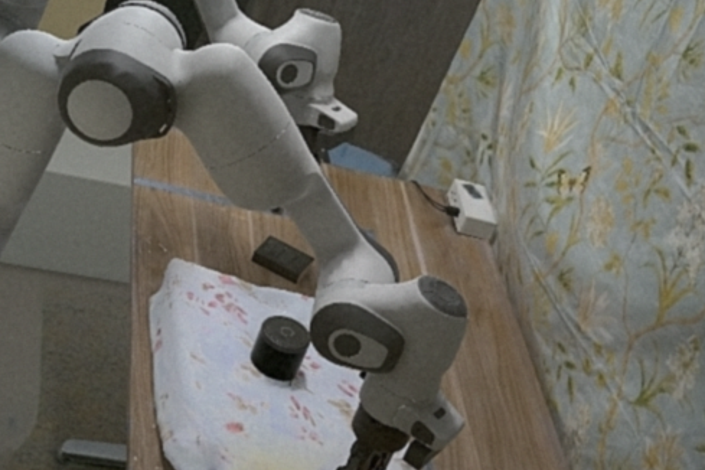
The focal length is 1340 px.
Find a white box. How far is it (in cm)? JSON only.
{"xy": [473, 201], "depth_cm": 274.7}
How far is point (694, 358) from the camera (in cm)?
196.1
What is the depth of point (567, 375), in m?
2.269
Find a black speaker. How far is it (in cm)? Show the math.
Location: (278, 364)
Edges: (268, 377), (291, 318)
Span in pixels = √((291 - 268)² + (377 - 318)²) = 63 px
Real span ≈ 9.8 cm
Depth = focal length × real span / span in pixels = 1340 × 9.8 / 63 = 208.4 cm
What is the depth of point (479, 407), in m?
2.274
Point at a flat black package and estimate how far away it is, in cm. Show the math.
Location: (277, 257)
Edges: (258, 246), (306, 272)
Span in pixels = √((306 - 258)² + (272 - 246)²) = 55 px
Real span ≈ 9.8 cm
Depth = focal length × real span / span in pixels = 1340 × 9.8 / 55 = 238.8 cm
